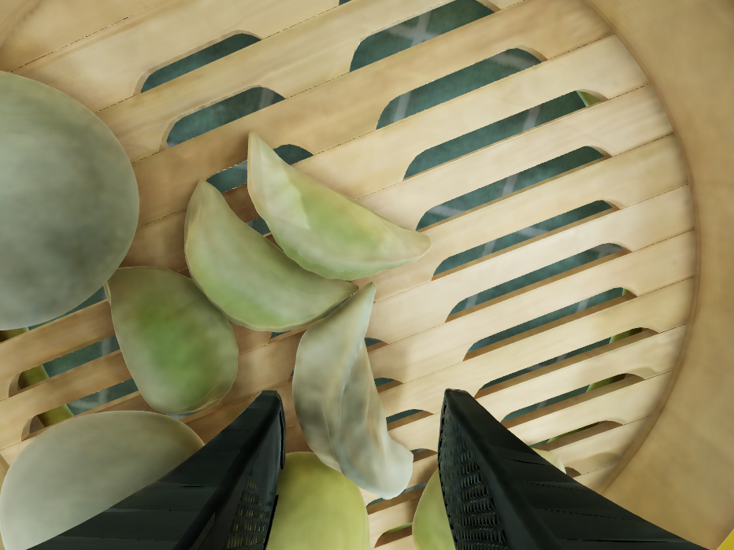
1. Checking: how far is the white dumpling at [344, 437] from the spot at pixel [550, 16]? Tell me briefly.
Roughly 4.3 in in a straight line.
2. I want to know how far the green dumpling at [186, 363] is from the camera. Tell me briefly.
The depth is 4.3 in.
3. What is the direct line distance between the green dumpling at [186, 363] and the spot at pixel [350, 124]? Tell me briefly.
roughly 2.8 in
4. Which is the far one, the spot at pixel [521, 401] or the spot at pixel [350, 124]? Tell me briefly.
The spot at pixel [521, 401] is more distant.
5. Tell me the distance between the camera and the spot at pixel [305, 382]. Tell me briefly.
Roughly 4.3 in.
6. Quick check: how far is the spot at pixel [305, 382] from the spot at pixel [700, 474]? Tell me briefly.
It's about 4.3 in.
